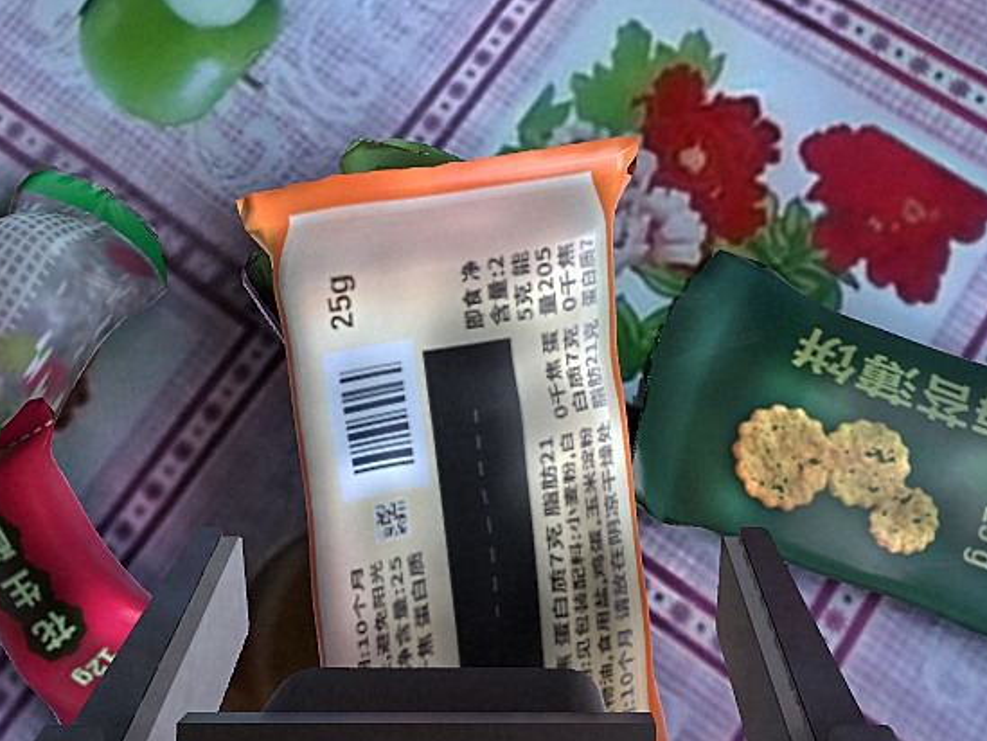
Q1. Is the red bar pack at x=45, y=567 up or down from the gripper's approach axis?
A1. down

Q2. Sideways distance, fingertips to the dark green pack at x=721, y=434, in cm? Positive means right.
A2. +4.6

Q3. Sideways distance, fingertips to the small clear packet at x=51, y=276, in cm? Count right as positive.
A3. -8.6

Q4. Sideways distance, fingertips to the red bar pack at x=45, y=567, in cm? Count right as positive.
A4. -8.0

